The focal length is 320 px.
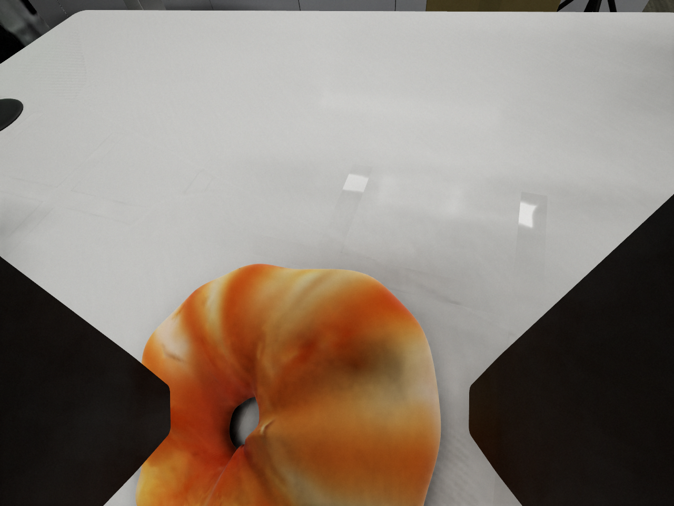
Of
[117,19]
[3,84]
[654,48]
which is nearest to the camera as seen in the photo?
[654,48]

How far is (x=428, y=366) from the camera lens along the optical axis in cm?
9.9

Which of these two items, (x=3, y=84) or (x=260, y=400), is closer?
(x=260, y=400)

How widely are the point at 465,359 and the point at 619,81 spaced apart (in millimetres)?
213

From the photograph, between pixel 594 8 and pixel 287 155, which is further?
pixel 594 8

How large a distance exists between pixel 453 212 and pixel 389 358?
10.1 cm

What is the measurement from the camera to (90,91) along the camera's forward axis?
0.900 feet

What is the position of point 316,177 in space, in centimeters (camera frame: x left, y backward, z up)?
(1.2, -18.8, 4.4)

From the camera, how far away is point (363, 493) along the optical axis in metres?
0.074

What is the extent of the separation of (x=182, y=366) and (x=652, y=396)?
0.388ft

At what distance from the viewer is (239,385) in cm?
10.5

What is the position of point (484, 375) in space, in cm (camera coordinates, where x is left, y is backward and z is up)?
(-3.2, -7.0, -2.7)

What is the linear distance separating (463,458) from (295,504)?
62 millimetres

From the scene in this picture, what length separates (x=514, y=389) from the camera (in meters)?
0.059

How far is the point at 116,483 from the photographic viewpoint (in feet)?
0.196

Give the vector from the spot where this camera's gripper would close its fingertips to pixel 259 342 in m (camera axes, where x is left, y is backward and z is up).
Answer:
(0.019, -0.017, 0.011)

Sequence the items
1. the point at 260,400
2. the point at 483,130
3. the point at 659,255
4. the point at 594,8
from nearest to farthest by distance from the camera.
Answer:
1. the point at 659,255
2. the point at 260,400
3. the point at 483,130
4. the point at 594,8

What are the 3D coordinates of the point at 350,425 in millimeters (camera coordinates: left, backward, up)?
(-3, -80, -43)

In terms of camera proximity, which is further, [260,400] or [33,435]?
[260,400]

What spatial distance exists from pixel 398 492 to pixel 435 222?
4.62 inches

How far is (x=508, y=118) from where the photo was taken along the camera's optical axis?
197 millimetres

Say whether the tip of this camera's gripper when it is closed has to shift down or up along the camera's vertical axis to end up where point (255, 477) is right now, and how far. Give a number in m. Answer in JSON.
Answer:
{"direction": "down", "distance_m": 0.025}

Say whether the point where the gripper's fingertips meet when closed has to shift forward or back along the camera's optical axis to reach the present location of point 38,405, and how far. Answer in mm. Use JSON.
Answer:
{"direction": "back", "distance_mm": 33}

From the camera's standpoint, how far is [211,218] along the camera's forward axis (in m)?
0.181

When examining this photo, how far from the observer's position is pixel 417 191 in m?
0.174

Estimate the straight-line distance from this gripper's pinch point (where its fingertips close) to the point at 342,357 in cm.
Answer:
1.3

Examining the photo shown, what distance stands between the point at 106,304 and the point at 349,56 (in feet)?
0.798
